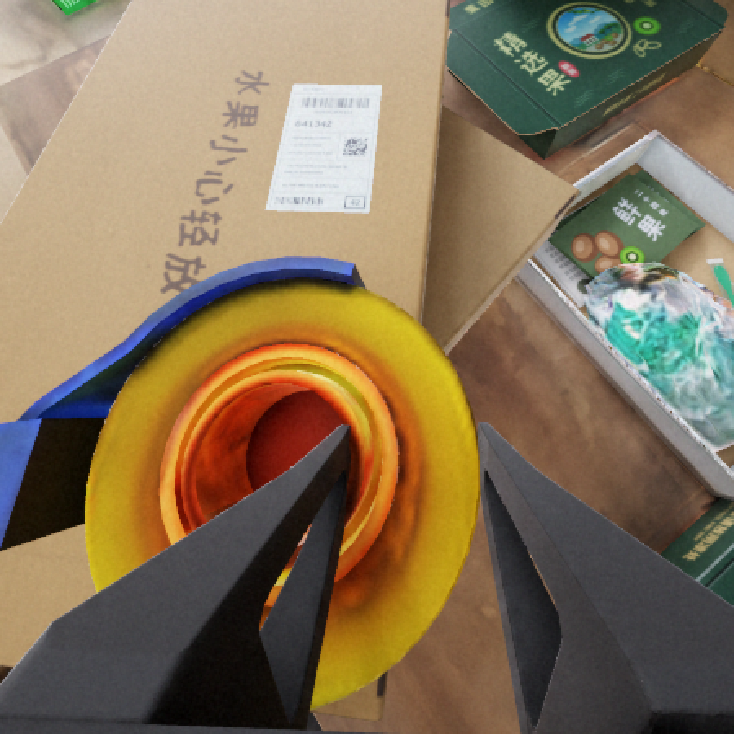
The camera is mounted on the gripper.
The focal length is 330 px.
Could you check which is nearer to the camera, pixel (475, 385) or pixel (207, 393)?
pixel (207, 393)

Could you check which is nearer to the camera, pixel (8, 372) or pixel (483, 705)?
pixel (8, 372)

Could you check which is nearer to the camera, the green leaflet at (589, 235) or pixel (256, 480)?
pixel (256, 480)

